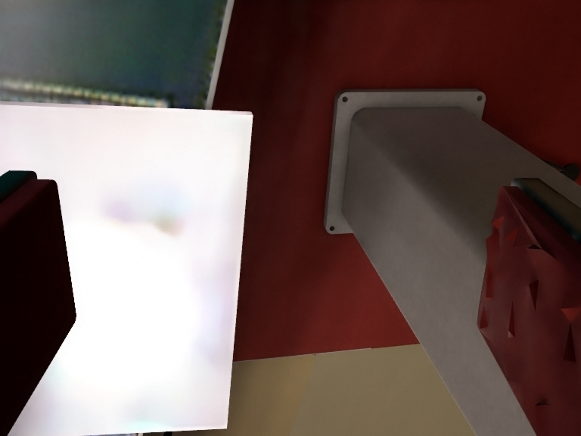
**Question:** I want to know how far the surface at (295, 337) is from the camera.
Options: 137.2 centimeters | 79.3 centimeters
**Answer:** 79.3 centimeters

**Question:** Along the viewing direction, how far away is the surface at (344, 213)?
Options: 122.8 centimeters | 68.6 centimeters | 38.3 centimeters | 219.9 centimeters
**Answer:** 68.6 centimeters

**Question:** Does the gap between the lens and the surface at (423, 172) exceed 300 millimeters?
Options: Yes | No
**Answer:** Yes

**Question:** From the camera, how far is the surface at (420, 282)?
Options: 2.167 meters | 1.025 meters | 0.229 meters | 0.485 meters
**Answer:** 0.485 meters

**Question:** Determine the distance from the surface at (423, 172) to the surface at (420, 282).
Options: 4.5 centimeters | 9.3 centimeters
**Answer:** 9.3 centimeters

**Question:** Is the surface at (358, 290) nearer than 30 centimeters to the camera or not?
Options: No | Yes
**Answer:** No

